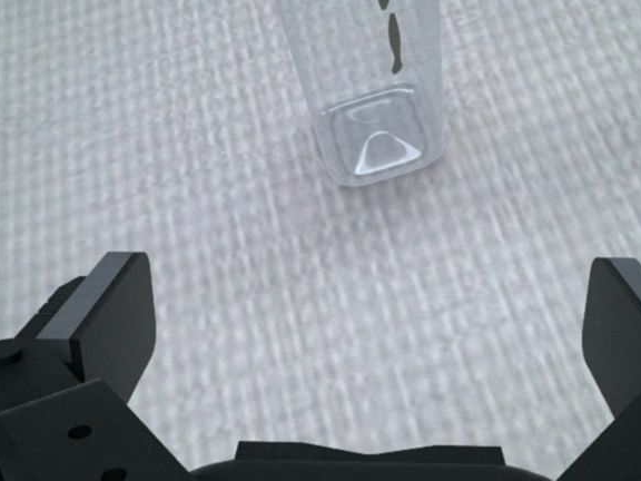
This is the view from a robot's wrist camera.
**What's the distance from my viewpoint to point [637, 434]? Report lengths in m. Answer in JSON.**
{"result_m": 0.078}

**So which is further, point [109, 287] or point [70, 376]? Answer in JSON.**
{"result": "point [109, 287]"}

**Work out how far point [68, 443] is from the camera's viewpoint. Report lengths in m. Answer in JSON.**
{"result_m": 0.079}

